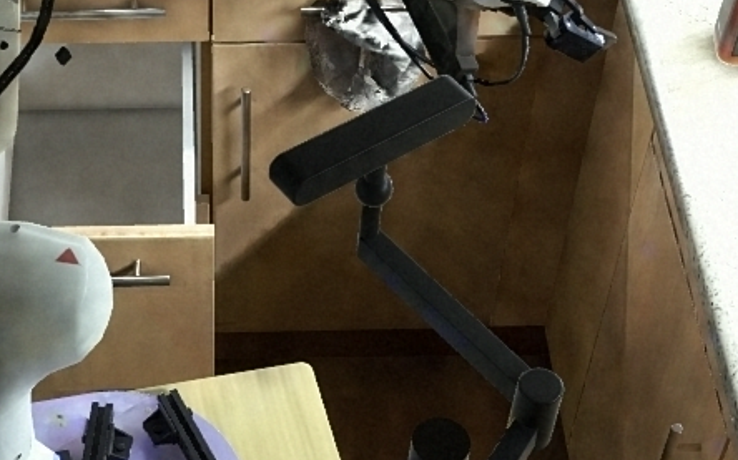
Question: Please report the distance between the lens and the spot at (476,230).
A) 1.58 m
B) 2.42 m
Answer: B

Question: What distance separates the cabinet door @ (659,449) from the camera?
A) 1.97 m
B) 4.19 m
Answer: A

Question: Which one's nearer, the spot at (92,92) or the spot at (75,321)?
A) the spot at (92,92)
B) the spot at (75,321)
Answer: B

